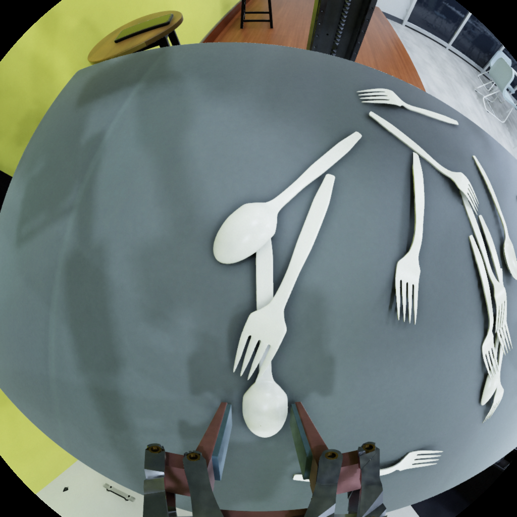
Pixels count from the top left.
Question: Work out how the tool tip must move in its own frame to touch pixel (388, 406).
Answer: Right 11.0cm, down 1.6cm, forward 1.2cm.

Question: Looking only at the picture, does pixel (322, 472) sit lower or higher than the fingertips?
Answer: Lower.

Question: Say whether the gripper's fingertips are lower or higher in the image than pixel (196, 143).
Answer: Lower.

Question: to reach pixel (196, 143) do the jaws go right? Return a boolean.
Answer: False

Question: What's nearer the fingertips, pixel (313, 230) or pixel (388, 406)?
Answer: Pixel (388, 406).

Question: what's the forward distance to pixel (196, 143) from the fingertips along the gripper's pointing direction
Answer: About 1.2cm.

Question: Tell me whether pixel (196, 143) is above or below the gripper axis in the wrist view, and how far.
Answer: Up 21.8cm.

